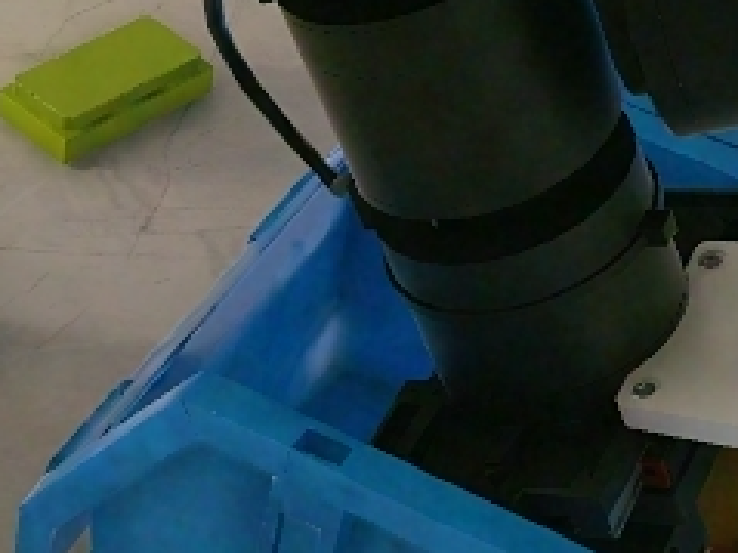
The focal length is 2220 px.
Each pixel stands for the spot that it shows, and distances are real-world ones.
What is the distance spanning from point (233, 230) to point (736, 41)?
0.928 feet

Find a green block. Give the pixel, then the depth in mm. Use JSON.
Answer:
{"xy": [60, 103], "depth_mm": 667}

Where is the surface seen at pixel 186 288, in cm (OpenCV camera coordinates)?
(-5.2, 0.4, 63.5)

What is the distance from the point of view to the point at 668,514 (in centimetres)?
45.8

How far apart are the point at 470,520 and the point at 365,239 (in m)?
0.168

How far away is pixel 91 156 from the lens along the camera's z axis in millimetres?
673

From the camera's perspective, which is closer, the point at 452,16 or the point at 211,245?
the point at 452,16

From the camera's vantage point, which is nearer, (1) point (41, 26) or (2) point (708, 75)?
(2) point (708, 75)

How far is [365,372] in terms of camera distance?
2.015ft

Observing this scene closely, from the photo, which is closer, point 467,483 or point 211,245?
point 467,483

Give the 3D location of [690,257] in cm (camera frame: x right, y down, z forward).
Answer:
(7.1, -0.4, 49.8)

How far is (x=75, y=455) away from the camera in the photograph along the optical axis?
48.3cm

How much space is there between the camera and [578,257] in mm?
441

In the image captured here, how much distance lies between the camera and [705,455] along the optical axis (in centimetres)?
46.7

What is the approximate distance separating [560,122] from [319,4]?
0.051 metres

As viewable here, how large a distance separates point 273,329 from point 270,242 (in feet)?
0.103

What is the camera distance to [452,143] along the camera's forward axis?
42.2cm

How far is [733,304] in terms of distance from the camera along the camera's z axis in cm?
46.5
